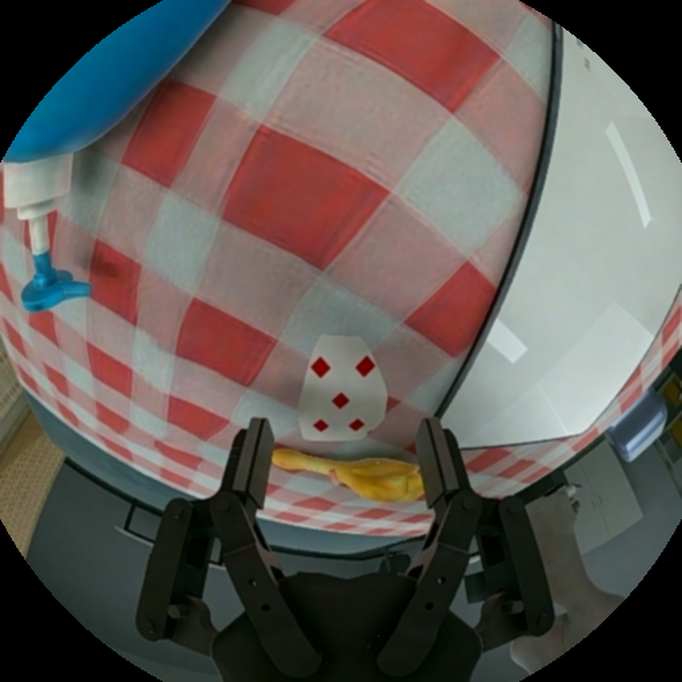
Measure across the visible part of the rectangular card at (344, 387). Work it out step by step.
Physical size ~ 4.6 cm
Edge pixels: (302, 387), (384, 387)
Apparent size = 384 - 302 = 82 px
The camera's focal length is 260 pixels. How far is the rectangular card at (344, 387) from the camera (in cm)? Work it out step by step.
Distance from the camera = focal length * physical size / apparent size = 260 * 4.6 / 82 = 14.6 cm
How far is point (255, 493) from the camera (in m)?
0.09
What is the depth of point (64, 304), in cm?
10.7
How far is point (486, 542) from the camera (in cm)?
7.4
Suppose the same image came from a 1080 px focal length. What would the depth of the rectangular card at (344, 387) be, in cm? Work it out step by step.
Distance from the camera = focal length * physical size / apparent size = 1080 * 4.6 / 82 = 60.6 cm
